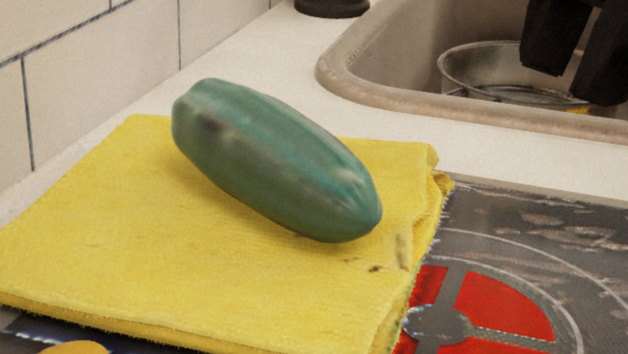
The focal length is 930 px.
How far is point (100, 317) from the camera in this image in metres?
0.19

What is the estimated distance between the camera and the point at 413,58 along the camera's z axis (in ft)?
1.61

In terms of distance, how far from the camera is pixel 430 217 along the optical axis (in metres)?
0.24

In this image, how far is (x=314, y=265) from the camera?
20.8 centimetres

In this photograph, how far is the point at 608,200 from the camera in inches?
10.26

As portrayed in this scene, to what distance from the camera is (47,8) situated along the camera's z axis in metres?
0.27

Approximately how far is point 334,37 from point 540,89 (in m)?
0.17

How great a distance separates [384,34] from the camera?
42.7cm

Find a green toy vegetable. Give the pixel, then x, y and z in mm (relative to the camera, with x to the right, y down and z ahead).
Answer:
[278,157], at (-8, -4, 210)

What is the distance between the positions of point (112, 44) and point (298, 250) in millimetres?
127

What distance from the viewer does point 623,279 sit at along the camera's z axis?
22.3 cm

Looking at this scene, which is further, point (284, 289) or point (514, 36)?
point (514, 36)

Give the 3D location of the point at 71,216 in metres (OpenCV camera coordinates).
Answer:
(-0.059, 0.009, 0.225)

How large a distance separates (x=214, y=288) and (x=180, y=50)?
177mm

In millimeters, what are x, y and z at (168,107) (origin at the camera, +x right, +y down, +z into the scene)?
(-51, -24, 324)

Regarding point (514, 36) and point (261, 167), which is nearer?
point (261, 167)

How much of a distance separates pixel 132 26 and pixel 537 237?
0.518 feet

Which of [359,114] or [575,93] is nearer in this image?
[359,114]
